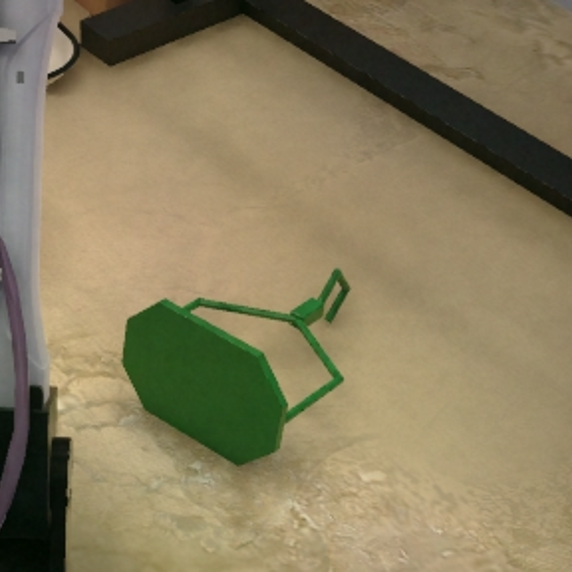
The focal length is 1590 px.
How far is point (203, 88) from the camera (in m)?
1.252
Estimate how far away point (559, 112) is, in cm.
123.6
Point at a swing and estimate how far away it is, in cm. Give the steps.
Location: (207, 390)
Edge pixels: (137, 393), (331, 359)
Span in pixels = √((331 - 137)² + (393 - 359)²) = 197 px
True span ≈ 11.9 cm
Distance = focal length · true span / span in pixels = 1590 · 11.9 / 197 = 96.0 cm
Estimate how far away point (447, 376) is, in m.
1.000
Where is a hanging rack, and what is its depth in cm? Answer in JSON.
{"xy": [382, 68], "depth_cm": 125.0}
